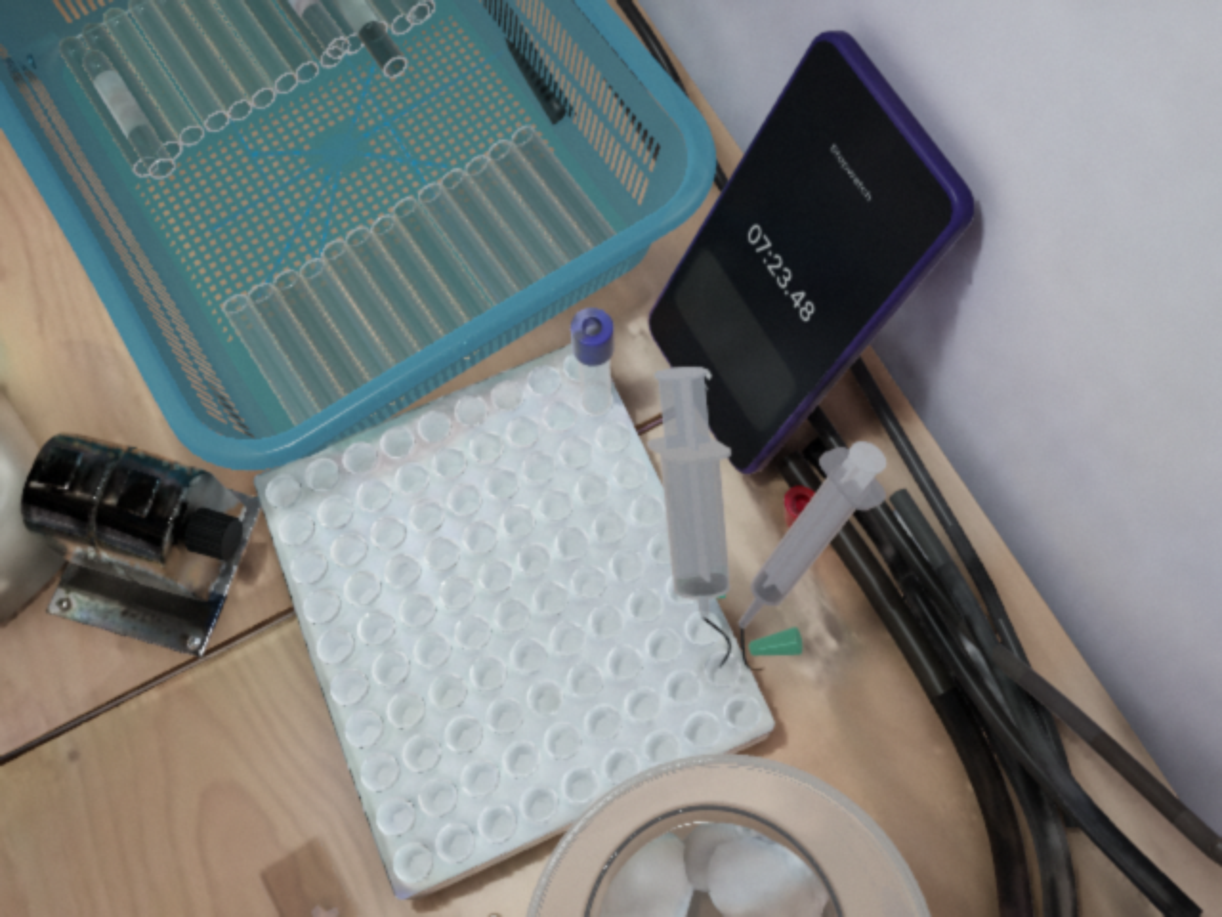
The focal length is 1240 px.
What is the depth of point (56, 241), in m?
0.551
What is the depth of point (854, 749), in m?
0.462
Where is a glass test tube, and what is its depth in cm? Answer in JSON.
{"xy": [325, 293], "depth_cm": 51.8}
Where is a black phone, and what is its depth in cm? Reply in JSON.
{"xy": [791, 316], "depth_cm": 43.9}
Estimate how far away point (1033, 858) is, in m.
0.447
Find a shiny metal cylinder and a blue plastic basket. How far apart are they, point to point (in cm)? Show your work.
Shiny metal cylinder: pixel (142, 530), depth ≈ 44.2 cm
Blue plastic basket: pixel (37, 35), depth ≈ 57.4 cm
Offset in the image plane ≈ 24.3 cm
Depth offset = 57.4 − 44.2 = 13.2 cm
Total distance = √(offset in the image plane² + depth offset²) = √(24.3² + 13.2²) = 27.7 cm
